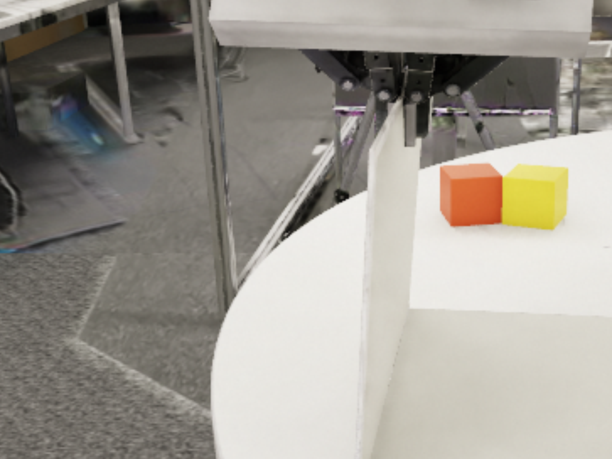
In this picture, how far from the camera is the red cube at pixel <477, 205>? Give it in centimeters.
89.8 centimetres
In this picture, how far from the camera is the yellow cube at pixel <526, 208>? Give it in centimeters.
88.2 centimetres
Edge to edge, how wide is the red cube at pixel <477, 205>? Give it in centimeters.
6.1 centimetres
